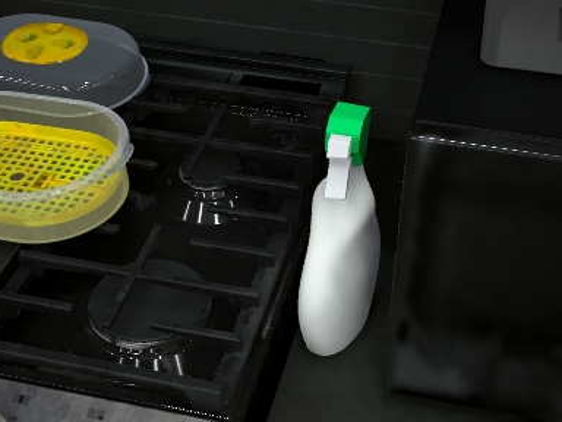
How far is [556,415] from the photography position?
89.0cm

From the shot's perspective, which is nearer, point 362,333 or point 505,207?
point 505,207

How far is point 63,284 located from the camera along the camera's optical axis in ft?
3.360

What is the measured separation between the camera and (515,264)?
79.4 centimetres

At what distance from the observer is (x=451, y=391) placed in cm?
90.6

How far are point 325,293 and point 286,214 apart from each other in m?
0.139

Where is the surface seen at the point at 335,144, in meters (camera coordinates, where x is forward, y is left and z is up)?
(0.815, -0.047, 0.057)

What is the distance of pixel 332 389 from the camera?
953mm

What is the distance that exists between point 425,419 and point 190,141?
1.360 feet

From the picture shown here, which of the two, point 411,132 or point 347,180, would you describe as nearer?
point 411,132

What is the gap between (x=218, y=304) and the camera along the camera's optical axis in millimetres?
976

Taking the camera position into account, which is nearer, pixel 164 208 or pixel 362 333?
pixel 362 333

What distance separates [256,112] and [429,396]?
44.7cm

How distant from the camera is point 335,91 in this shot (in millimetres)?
1193

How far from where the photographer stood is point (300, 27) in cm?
122.4

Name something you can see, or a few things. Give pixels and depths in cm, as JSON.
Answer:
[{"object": "clear plastic steamer container", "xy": [79, 208], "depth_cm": 95.0}, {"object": "white spray bottle", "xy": [338, 305], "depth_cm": 93.4}, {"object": "yellow steamer basket insert", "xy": [90, 141], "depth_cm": 106.2}, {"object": "grate", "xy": [224, 383], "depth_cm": 84.5}]

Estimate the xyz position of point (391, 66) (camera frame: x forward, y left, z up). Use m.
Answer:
(1.226, -0.141, 0.184)

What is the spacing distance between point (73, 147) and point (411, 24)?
43.8cm
